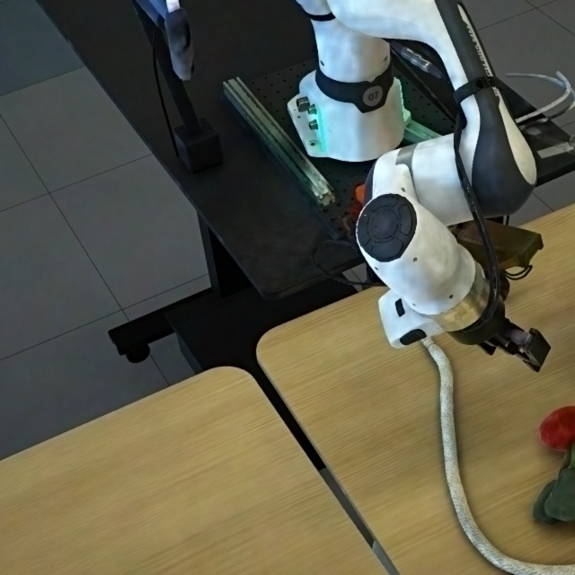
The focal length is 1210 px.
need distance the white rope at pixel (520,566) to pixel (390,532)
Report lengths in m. 0.17
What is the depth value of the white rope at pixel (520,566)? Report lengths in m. 1.44
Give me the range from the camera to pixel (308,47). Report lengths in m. 2.27
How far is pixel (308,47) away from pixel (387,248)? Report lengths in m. 1.12
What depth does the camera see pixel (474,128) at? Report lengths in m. 1.26
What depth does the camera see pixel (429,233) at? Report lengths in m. 1.23
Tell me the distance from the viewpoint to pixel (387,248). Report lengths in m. 1.23
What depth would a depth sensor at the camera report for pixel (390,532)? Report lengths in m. 1.51
